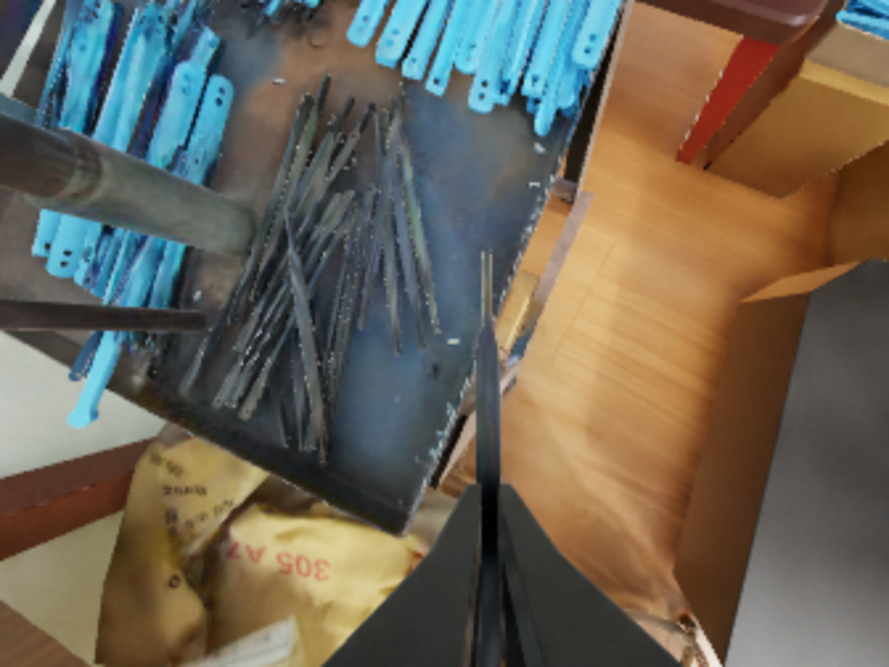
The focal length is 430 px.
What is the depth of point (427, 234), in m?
0.207
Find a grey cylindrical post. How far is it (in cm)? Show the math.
Location: (125, 189)
Edges: (102, 224), (129, 153)
Size in pixels = √((129 − 102)² + (224 − 153)²) = 76 px
Actual size ≈ 2.7 cm
Distance = focal length × actual size / size in pixels = 430 × 2.7 / 76 = 15.3 cm
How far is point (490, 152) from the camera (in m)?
0.206
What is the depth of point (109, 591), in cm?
39.7
